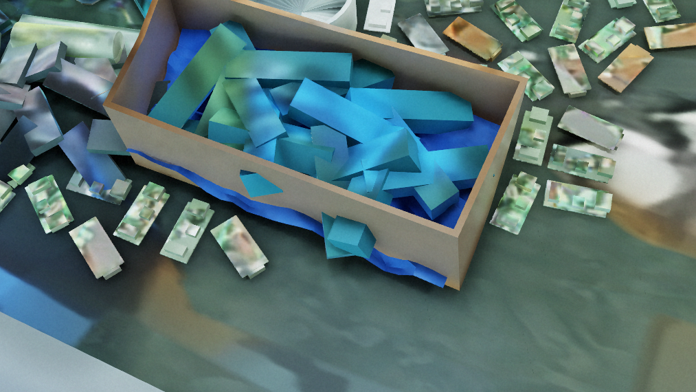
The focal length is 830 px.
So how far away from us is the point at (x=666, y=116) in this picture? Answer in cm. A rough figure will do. 44 centimeters
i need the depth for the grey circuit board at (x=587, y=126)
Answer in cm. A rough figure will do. 43 centimeters
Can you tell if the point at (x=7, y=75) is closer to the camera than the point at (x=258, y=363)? no
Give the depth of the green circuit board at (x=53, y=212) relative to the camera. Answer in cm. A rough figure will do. 43 centimeters
